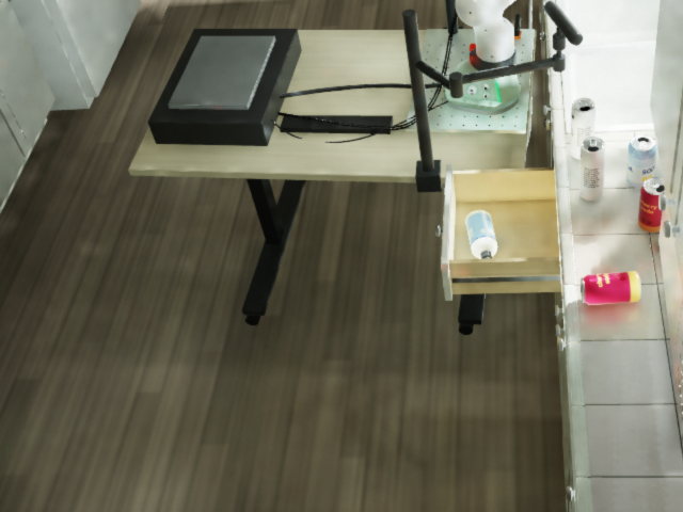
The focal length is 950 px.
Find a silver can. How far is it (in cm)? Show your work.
Location: (587, 161)
Endpoints: (592, 136), (592, 200)
Span in pixels = 200 - 136 = 64 px
Actual span ≈ 15.8 cm
Depth = focal length * actual span / span in pixels = 950 * 15.8 / 64 = 234.5 cm
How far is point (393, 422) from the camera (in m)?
2.990
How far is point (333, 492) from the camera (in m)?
2.845
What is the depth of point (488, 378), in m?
3.068
